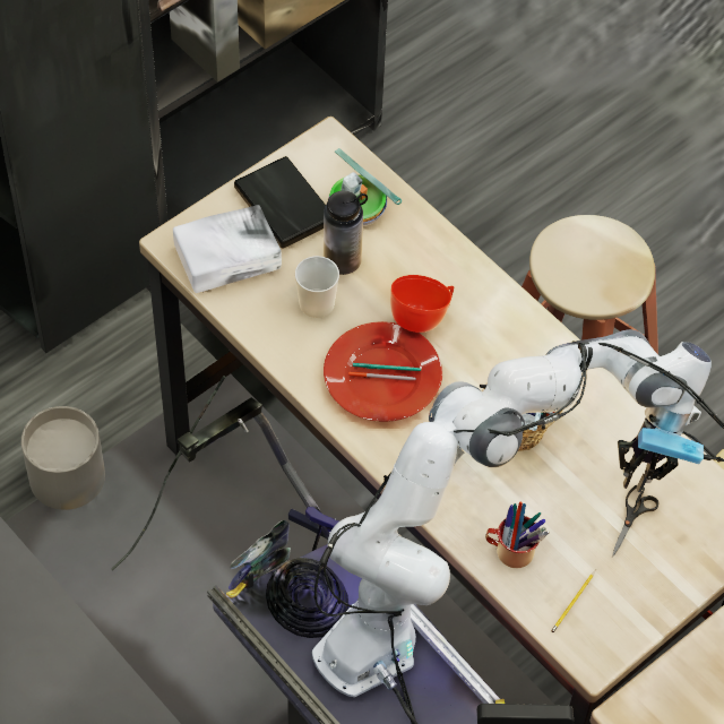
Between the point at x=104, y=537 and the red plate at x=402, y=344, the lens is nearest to the red plate at x=402, y=344.
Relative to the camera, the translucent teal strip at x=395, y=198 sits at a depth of 4.75 m.
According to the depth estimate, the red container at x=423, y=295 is 4.63 m from the camera.
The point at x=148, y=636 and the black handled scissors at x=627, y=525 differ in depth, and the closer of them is the black handled scissors at x=627, y=525.
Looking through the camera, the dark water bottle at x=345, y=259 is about 4.64 m away.
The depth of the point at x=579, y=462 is 4.43 m.
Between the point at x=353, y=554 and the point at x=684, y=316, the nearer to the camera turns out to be the point at x=353, y=554.
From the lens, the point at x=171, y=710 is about 5.09 m away.
